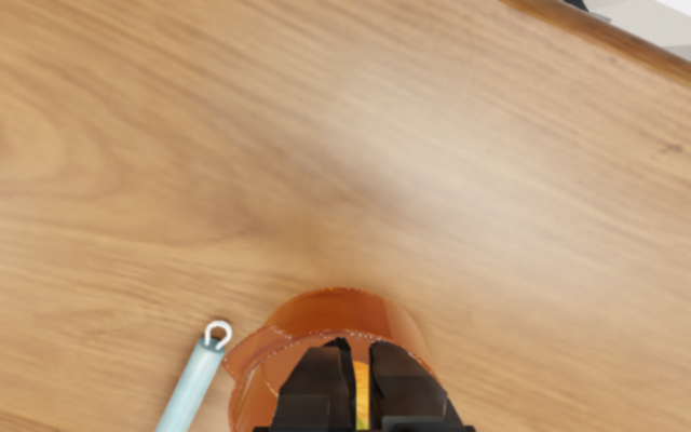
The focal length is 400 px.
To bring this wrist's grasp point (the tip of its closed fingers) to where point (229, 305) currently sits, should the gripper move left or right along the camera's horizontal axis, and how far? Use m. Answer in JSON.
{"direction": "left", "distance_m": 0.057}

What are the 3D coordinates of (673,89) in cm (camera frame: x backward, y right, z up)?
(-14.8, 12.1, 4.7)

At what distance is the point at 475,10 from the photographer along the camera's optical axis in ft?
0.46

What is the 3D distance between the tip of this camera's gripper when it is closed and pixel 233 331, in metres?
0.09

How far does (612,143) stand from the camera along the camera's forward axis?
6.10 inches

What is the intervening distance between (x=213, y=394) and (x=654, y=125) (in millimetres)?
227

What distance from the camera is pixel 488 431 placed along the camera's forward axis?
207 millimetres

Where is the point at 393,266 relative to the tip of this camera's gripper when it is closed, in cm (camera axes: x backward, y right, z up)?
(-5.7, 1.7, 2.7)

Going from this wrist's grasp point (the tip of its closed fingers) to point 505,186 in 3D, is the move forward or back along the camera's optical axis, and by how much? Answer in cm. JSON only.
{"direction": "forward", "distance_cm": 4.4}

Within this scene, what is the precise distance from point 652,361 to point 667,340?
0.49 inches

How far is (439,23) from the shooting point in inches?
5.55

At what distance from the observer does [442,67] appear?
0.15 metres

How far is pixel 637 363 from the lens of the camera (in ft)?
0.63

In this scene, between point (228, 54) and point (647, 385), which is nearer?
point (228, 54)

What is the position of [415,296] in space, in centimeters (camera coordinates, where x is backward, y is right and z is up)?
(-17.9, 3.1, -3.6)

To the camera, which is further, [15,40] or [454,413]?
[15,40]

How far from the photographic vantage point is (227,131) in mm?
155

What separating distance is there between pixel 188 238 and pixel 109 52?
0.08 meters

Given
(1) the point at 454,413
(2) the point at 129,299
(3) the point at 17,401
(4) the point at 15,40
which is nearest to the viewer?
(1) the point at 454,413

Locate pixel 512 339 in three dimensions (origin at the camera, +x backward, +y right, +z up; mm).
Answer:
(-187, 78, -58)

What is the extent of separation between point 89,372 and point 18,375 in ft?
0.12

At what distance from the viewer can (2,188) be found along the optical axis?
0.16m

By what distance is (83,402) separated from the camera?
0.20 m

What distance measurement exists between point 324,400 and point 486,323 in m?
0.13

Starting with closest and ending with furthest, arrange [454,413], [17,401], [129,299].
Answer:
[454,413]
[129,299]
[17,401]

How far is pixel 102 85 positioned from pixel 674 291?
25.2cm

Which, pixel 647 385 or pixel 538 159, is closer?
pixel 538 159
